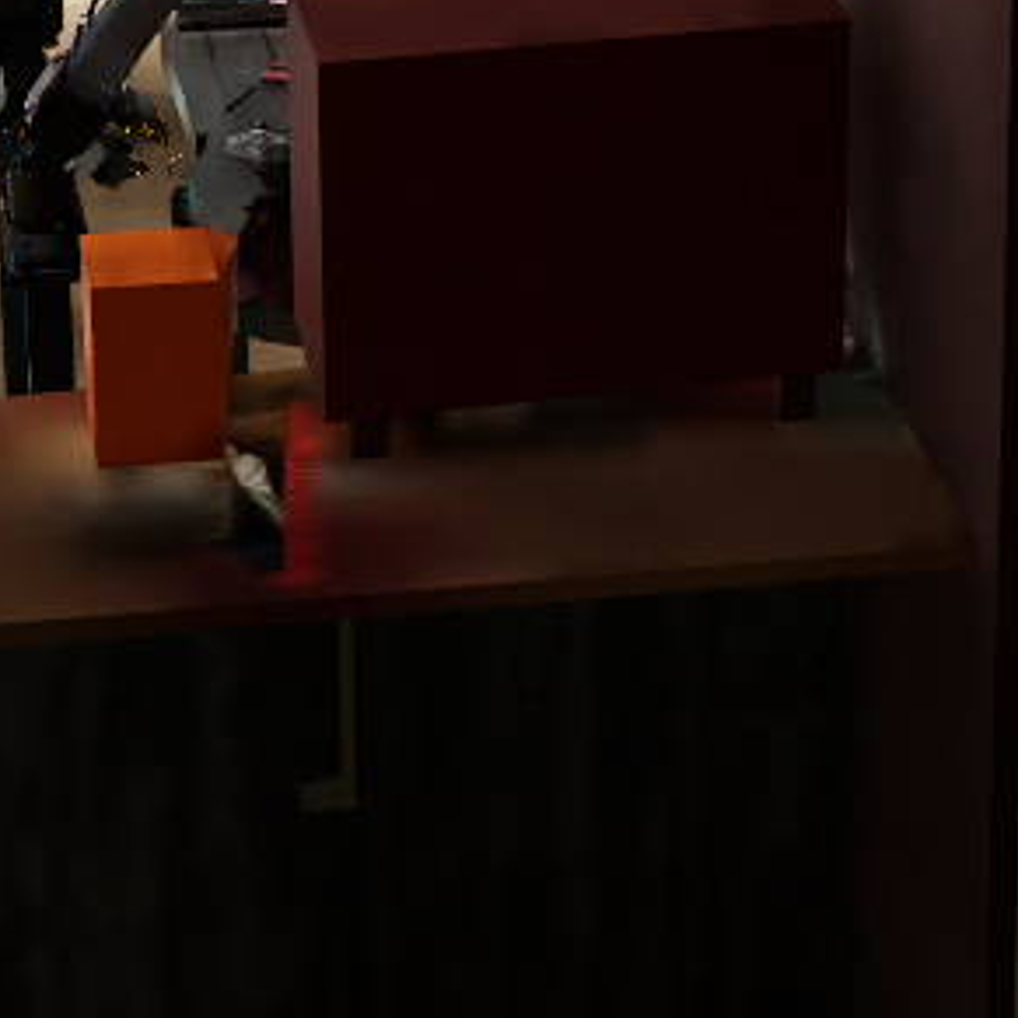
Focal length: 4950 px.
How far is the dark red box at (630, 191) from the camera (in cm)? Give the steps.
Physical size ≈ 44.6 cm
Edges: (290, 218), (846, 174)
Apparent size = √((846 - 290)² + (218 - 174)²) = 558 px
Distance from the camera = focal length · physical size / apparent size = 4950 · 44.6 / 558 = 395.6 cm
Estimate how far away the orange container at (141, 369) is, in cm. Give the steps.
Physical size ≈ 18.8 cm
Edges: (160, 231), (160, 464)
Apparent size = 464 - 231 = 233 px
Distance from the camera = focal length · physical size / apparent size = 4950 · 18.8 / 233 = 399.4 cm
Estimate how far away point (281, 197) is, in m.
4.588
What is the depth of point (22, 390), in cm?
522.7
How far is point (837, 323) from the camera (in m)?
3.971
